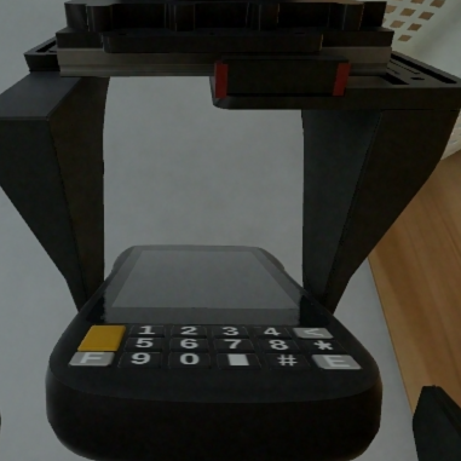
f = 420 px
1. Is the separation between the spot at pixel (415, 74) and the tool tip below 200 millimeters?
yes
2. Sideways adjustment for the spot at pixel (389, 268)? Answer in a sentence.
The left/right gap between the gripper fingers and the spot at pixel (389, 268) measures 188 millimeters to the right.
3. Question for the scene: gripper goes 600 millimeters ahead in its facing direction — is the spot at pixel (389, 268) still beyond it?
no
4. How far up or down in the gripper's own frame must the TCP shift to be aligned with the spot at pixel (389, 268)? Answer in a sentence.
For the arm to point straight at the spot at pixel (389, 268), its up/down shift in the gripper's frame is 122 millimeters down.
